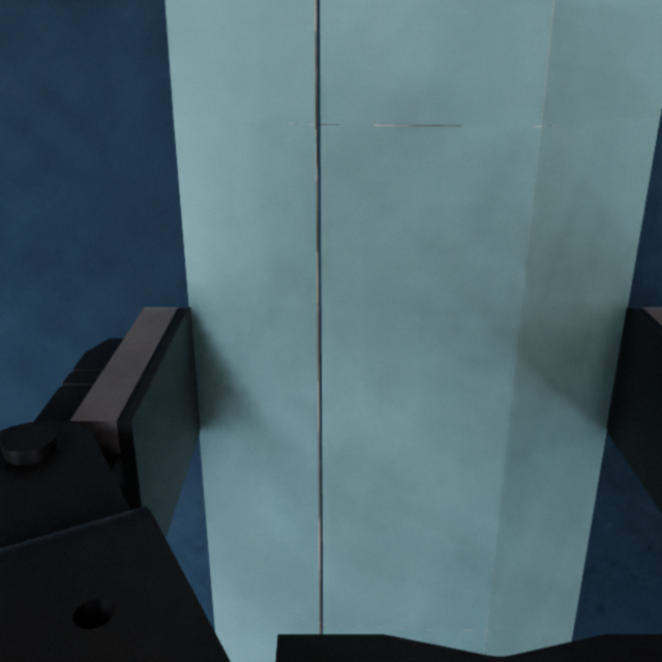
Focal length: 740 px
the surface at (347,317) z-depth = 10.3 centimetres.
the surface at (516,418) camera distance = 10.9 centimetres.
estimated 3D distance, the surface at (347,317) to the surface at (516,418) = 3.0 centimetres.
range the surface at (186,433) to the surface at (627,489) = 16.7 centimetres.
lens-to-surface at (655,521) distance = 23.2 centimetres.
